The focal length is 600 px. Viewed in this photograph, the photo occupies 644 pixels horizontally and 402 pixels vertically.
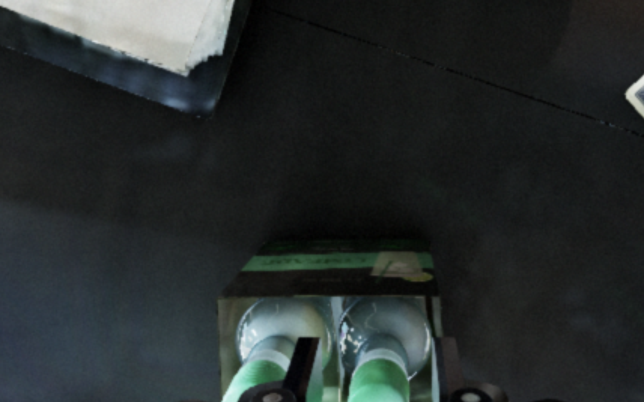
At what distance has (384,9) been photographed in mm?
372

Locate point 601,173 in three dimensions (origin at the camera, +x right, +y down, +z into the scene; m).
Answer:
(0.184, -0.018, 0.370)

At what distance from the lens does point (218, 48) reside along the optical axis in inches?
12.38

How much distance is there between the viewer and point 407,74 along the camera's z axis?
1.236 feet

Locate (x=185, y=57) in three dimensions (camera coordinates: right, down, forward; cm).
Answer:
(-6.5, -7.2, 30.9)

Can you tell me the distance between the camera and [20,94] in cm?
41.4

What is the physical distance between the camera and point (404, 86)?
378 mm

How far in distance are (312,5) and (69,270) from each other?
0.789ft

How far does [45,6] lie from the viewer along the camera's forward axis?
0.312 m

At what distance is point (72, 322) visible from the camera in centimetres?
43.8

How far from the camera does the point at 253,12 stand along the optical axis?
1.258ft

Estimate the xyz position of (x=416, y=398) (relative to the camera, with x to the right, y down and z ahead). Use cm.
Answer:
(5.0, 9.9, 30.0)

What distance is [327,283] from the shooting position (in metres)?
0.309
